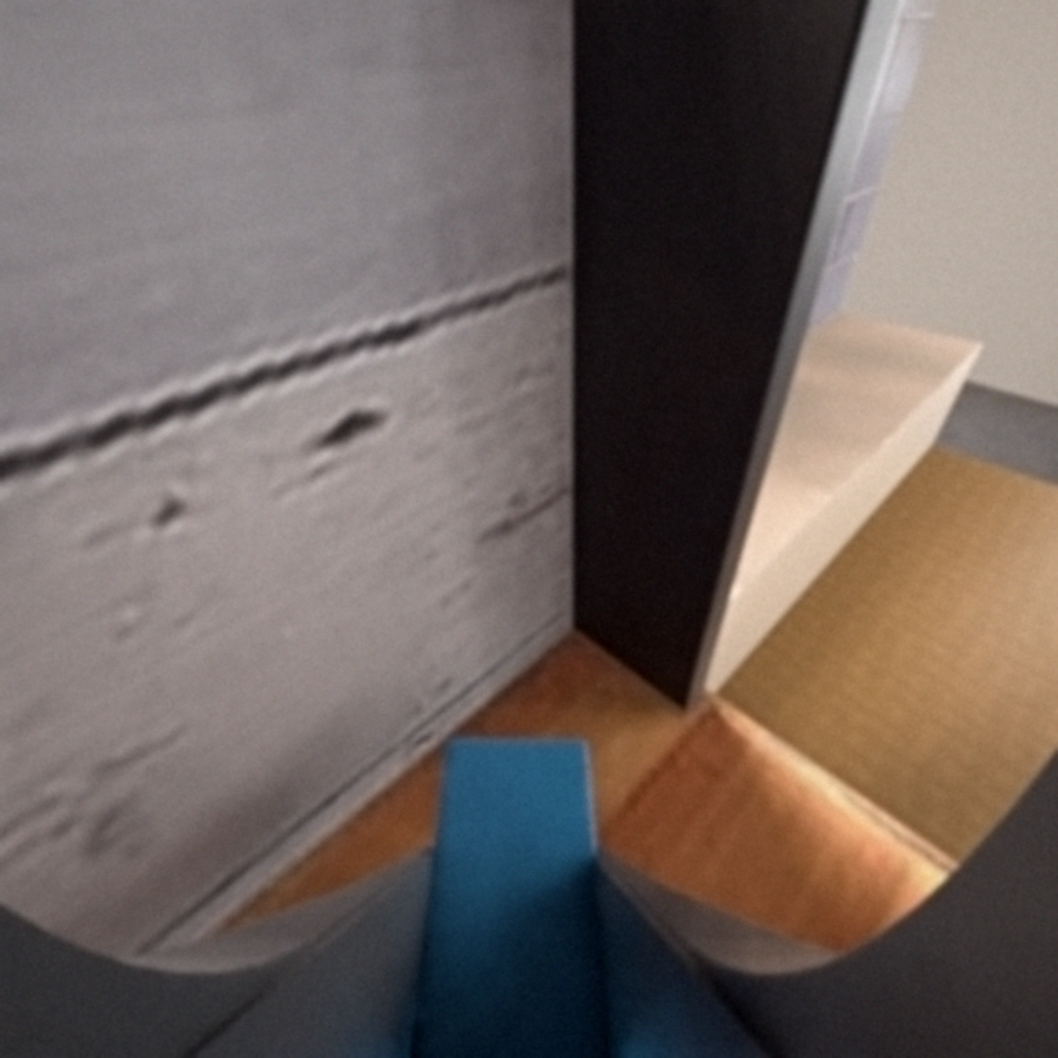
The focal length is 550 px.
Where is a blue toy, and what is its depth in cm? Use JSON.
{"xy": [481, 909], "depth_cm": 9.4}
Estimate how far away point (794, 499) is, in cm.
40.8
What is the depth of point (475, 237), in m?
0.097
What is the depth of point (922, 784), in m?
0.372
